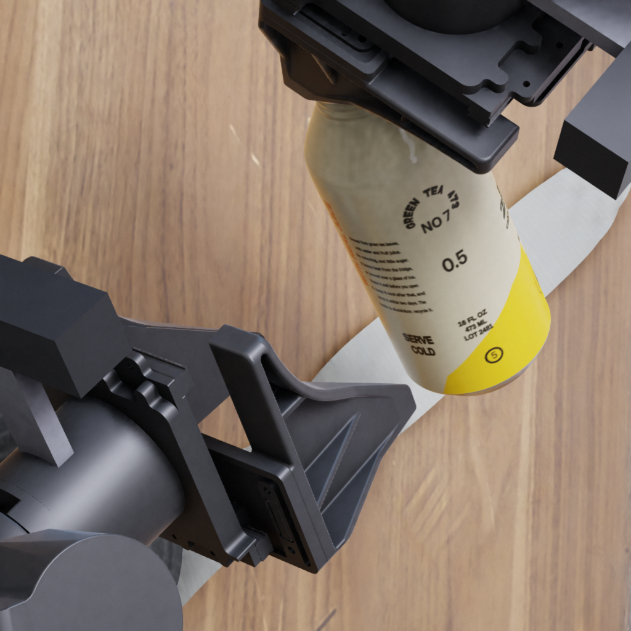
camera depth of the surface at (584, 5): 84.0 cm
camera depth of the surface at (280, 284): 119.1 cm
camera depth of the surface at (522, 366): 105.0 cm
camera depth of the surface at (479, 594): 124.9 cm
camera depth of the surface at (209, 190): 117.1 cm
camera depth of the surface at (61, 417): 89.2 cm
